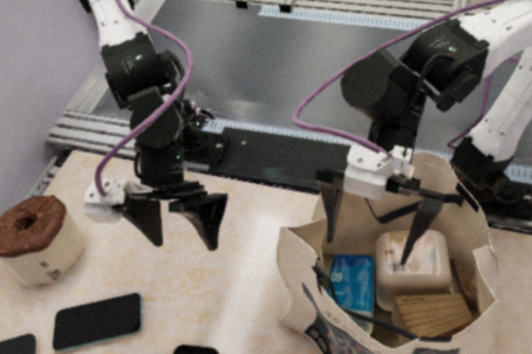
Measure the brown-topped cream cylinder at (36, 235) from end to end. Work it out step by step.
Physical span ≈ 15.1 cm
Edges: (9, 208), (70, 269)
Span in pixels = √((70 − 9)² + (269 − 208)²) = 86 px
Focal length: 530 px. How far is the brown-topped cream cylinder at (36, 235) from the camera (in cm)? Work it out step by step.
Depth = focal length × physical span ÷ span in pixels = 530 × 15.1 ÷ 86 = 93.1 cm
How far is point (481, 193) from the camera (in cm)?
93.0
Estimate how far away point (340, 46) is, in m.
1.283
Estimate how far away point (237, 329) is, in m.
0.873
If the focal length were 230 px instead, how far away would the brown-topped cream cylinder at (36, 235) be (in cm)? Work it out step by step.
Depth = focal length × physical span ÷ span in pixels = 230 × 15.1 ÷ 86 = 40.4 cm
